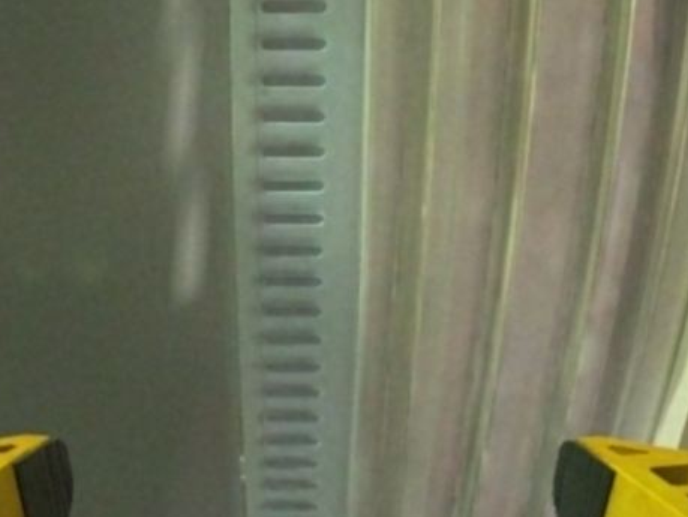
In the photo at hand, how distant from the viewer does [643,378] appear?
295 millimetres

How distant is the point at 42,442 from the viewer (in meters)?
0.118

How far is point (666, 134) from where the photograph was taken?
0.856ft

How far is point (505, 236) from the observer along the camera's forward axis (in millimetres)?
256

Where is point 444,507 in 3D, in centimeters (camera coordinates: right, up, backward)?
(4.0, -9.8, -29.5)

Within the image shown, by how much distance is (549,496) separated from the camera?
0.972ft

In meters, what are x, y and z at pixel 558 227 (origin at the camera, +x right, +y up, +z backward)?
(0.069, 0.010, -0.245)

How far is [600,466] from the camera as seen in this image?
0.363 ft

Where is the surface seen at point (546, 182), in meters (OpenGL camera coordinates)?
(0.064, 0.024, -0.239)

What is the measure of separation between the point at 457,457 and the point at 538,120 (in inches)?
5.10

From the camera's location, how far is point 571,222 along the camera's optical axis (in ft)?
0.803

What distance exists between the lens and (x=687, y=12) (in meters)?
0.242

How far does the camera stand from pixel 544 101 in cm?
22.7
